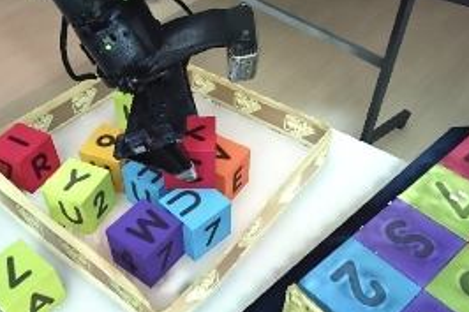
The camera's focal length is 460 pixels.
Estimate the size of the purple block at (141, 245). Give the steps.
Physical size ~ 7.0 cm
Endpoints: (121, 266), (172, 215)
Size in the image = sqrt((172 - 121)**2 + (266 - 215)**2) = 72 px
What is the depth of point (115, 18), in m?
0.324
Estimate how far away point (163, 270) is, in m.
0.431
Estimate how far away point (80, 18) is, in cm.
32.2
